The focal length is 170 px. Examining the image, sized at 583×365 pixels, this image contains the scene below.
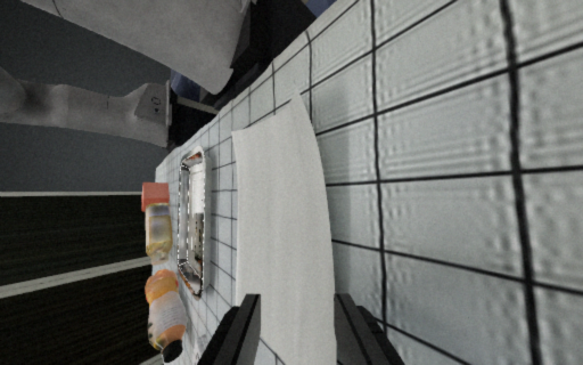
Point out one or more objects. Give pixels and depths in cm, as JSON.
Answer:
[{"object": "orange drink bottle", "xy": [167, 297], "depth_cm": 38.2}, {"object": "metallic tray", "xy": [197, 220], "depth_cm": 34.1}, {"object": "yellow drink bottle", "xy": [162, 229], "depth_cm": 50.3}]

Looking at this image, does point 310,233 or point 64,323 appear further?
point 64,323

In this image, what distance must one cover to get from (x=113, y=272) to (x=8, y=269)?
362 millimetres

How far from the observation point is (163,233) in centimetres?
49.9

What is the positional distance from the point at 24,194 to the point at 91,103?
1.132m

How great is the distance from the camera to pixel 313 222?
123mm

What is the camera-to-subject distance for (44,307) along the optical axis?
774 mm

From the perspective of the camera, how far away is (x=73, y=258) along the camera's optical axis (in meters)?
0.919

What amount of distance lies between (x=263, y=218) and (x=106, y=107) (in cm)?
60.8

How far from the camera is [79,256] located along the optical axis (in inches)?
36.87

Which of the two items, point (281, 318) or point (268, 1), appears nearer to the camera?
point (281, 318)

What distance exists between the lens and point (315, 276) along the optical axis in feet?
0.402

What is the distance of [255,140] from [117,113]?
0.559 metres

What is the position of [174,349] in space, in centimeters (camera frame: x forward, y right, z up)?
(31.2, -21.3, -30.4)

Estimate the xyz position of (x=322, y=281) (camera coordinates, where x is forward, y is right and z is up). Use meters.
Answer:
(0.116, 0.021, -0.067)

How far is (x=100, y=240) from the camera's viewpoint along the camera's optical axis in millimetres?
1023

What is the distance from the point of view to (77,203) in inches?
42.03
